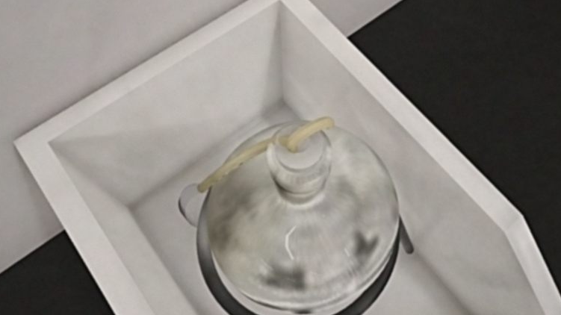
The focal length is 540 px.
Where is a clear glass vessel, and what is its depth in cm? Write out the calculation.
Pixel: (263, 232)
Edge pixels: (230, 281), (384, 165)
Apparent span = √((384 - 230)² + (281 - 165)²) = 193 px
True span ≈ 6.7 cm
Distance = focal length · true span / apparent span = 540 · 6.7 / 193 = 18.7 cm
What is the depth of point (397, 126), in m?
0.25
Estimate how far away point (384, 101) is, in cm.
25.5
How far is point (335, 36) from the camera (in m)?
0.27
